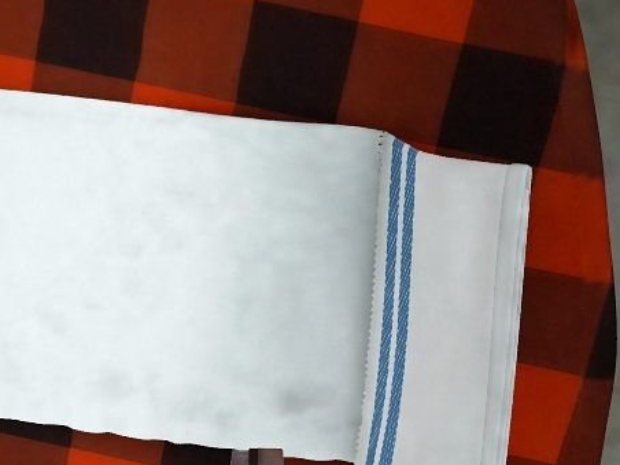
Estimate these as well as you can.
Prompt: How far does the camera sit from the spot at (x=253, y=369) in metres? Answer in a sentence.
Response: In this image, the depth of the spot at (x=253, y=369) is roughly 0.354 m.

Prompt: Please give distance of the spot at (x=155, y=98) from the spot at (x=206, y=336). [metres] Answer in a sentence.
Response: The actual distance between the spot at (x=155, y=98) and the spot at (x=206, y=336) is close to 0.100 m.

Prompt: Find the distance between the spot at (x=237, y=303) and the camera. [metres] Answer in a sentence.
Response: Looking through the camera, the spot at (x=237, y=303) is about 0.349 m away.

